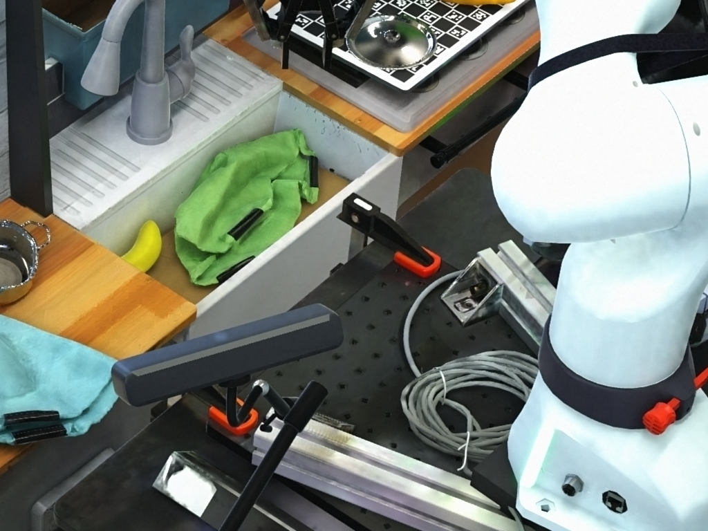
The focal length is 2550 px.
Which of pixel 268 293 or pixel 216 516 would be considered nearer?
pixel 216 516

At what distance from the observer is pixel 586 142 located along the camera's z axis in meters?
1.842

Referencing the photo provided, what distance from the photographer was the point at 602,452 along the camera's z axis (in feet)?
6.666

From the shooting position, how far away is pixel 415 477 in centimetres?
214.4

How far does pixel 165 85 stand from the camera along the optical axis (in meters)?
2.642

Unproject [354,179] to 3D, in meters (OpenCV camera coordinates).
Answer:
(0.000, -0.094, 2.775)

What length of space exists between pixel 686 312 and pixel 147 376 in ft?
1.397

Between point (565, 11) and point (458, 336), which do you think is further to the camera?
point (458, 336)

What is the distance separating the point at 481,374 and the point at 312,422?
17.4cm

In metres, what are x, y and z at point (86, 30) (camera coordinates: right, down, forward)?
(-0.277, -0.243, 2.639)

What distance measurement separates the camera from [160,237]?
2682 millimetres

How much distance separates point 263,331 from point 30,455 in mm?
590

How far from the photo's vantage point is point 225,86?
2.757 metres

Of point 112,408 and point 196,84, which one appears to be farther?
point 196,84

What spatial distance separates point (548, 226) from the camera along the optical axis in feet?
6.080

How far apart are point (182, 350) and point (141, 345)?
60.5 centimetres

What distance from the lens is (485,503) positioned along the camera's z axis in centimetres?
212.2
